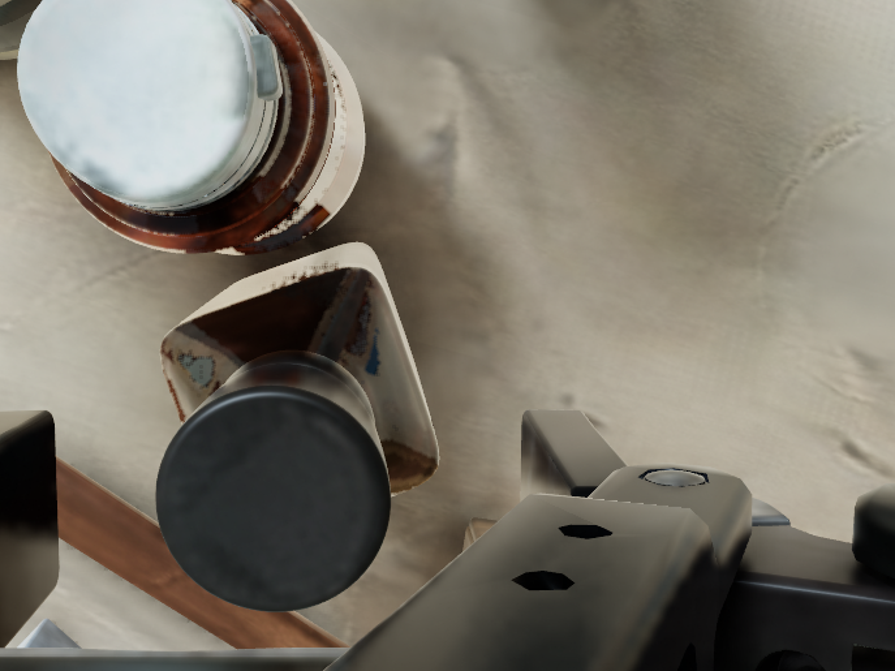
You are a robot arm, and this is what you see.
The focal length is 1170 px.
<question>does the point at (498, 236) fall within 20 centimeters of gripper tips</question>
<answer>yes</answer>
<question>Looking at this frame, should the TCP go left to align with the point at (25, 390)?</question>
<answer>yes</answer>
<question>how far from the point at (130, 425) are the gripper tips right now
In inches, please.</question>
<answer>Estimated at 6.0 inches.</answer>
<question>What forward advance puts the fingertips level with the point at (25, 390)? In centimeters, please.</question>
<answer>The point at (25, 390): 14.1 centimeters.</answer>
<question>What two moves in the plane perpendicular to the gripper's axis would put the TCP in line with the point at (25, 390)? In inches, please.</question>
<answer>Go 3.0 inches to the left and 0.5 inches down.</answer>
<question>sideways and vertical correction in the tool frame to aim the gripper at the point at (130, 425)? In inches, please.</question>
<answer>Aligning the claw with the point at (130, 425) in the gripper's frame takes 2.0 inches to the left and 0.9 inches down.</answer>
